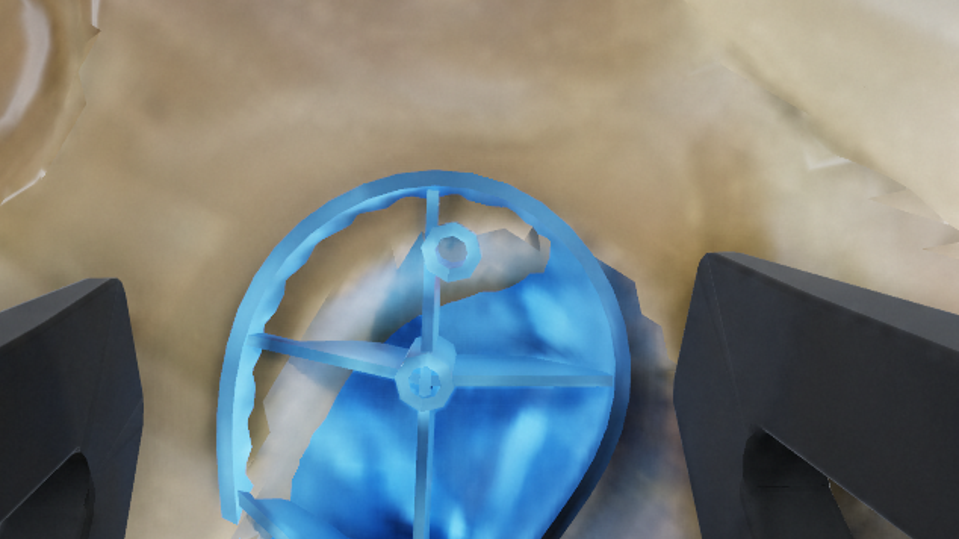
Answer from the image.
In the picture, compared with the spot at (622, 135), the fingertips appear lower.
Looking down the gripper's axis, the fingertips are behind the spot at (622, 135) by 2 centimeters.
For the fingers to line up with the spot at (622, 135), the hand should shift 2 centimeters to the right.
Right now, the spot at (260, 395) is 2 centimeters from the gripper tips.
